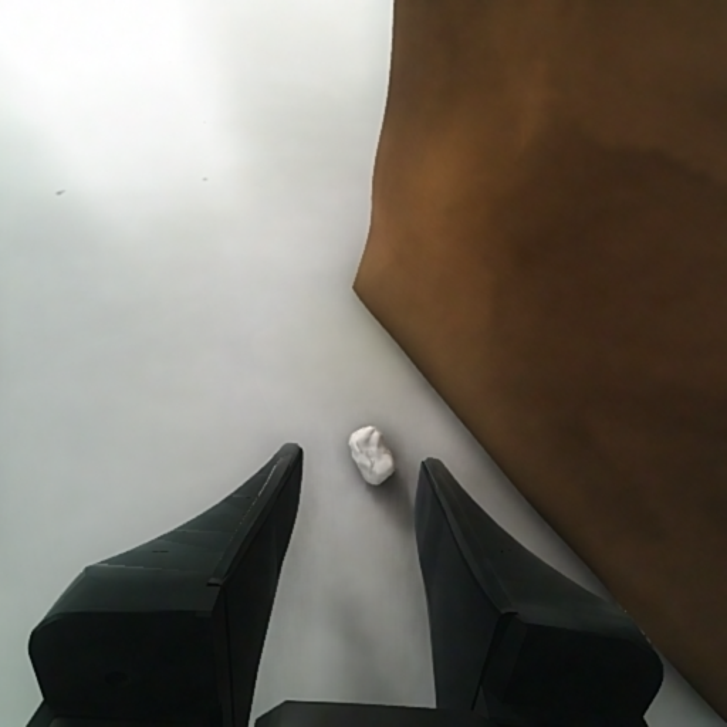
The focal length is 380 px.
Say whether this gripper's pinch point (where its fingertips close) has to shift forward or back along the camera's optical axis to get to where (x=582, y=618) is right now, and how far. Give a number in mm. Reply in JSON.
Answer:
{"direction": "back", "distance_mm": 69}

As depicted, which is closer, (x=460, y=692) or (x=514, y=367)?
(x=460, y=692)

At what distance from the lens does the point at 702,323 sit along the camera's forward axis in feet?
0.234

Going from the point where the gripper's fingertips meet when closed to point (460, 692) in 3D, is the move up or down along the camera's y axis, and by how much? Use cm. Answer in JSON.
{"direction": "down", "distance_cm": 2.4}

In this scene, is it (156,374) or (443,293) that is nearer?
(443,293)

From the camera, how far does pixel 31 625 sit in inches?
4.76

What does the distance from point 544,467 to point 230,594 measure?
108 mm

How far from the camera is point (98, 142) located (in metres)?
0.229

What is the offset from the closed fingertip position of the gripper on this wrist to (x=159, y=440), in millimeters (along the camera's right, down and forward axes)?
(-79, -5, 25)

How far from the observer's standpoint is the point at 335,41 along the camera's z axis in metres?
0.304

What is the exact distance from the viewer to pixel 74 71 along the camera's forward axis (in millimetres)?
261

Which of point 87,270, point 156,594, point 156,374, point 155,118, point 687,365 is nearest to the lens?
point 156,594

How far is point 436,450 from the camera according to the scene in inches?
6.13

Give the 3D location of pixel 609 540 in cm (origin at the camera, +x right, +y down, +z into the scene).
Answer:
(7.8, 5.6, 12.2)

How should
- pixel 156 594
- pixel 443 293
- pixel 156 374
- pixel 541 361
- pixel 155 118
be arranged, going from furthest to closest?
pixel 155 118
pixel 156 374
pixel 443 293
pixel 541 361
pixel 156 594

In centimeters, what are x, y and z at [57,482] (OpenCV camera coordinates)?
(-11.2, 4.3, 14.1)

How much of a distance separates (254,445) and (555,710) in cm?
12.0

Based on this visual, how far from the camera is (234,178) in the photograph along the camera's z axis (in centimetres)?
22.3

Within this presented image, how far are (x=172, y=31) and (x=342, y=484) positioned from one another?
362mm

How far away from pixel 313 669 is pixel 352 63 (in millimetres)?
365

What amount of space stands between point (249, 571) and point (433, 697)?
0.094 metres

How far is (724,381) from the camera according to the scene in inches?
2.77

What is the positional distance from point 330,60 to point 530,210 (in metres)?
0.286

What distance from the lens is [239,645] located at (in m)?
0.064

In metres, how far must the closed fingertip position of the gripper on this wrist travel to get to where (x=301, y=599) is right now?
0.049

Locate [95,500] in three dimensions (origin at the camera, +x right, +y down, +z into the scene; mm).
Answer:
(-97, 49, 139)

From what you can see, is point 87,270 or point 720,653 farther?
point 87,270
